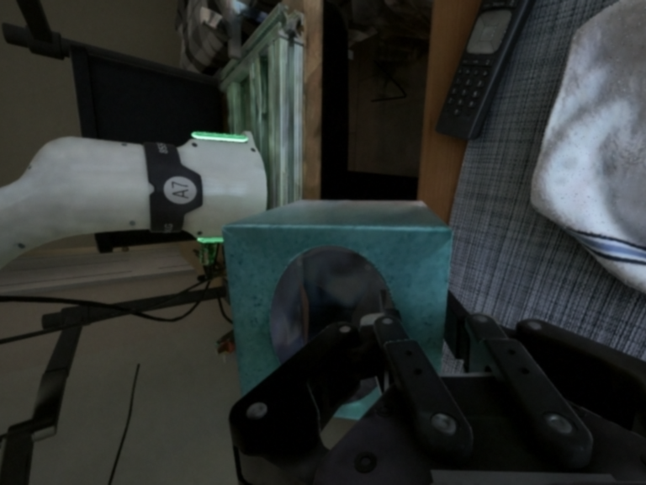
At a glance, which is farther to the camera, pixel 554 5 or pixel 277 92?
pixel 277 92

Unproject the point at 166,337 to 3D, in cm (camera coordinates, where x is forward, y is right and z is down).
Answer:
(125.5, -64.5, 39.8)

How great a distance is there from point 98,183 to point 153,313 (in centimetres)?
135.0

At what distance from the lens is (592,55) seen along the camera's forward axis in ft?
0.639

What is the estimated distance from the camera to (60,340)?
54.0 centimetres

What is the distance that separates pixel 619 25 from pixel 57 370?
0.742 m

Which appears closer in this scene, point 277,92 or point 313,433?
point 313,433

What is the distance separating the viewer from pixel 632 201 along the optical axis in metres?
0.182

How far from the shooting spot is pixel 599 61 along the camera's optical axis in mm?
193

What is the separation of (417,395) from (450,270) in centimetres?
29.7

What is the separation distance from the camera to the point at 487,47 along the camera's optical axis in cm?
25.6

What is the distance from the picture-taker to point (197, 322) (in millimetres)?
1391

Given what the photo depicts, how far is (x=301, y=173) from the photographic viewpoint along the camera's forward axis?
428 millimetres

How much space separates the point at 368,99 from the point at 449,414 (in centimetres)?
141.9

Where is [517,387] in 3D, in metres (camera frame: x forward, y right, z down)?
(0.070, 0.051, 0.038)

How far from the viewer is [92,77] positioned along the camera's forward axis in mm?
563

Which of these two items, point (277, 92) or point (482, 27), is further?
point (277, 92)
